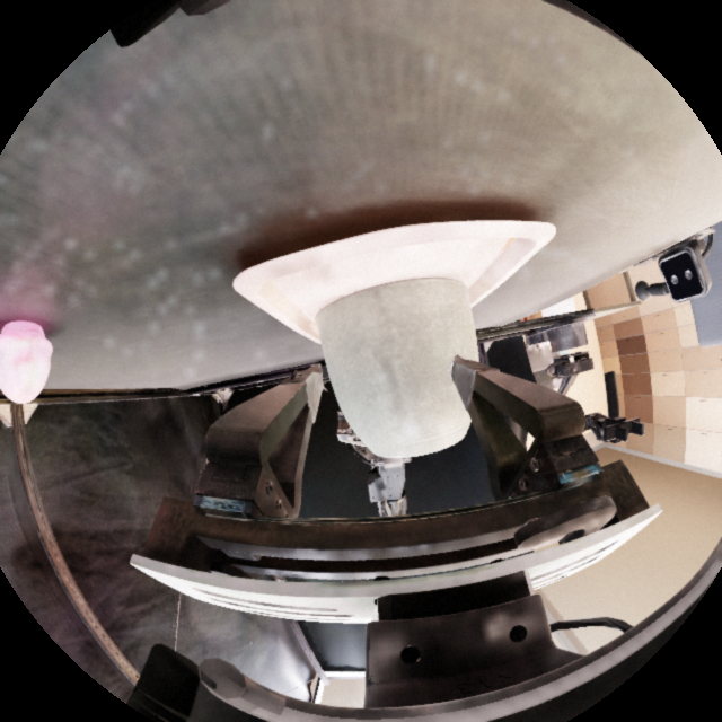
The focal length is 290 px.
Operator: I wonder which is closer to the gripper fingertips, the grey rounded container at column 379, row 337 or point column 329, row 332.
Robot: It's the grey rounded container that's closer.
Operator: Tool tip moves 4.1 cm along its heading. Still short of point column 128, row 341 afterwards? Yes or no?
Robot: no
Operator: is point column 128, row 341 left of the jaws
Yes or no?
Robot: yes
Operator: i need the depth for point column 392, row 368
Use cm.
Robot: The camera is 16.6 cm from point column 392, row 368.
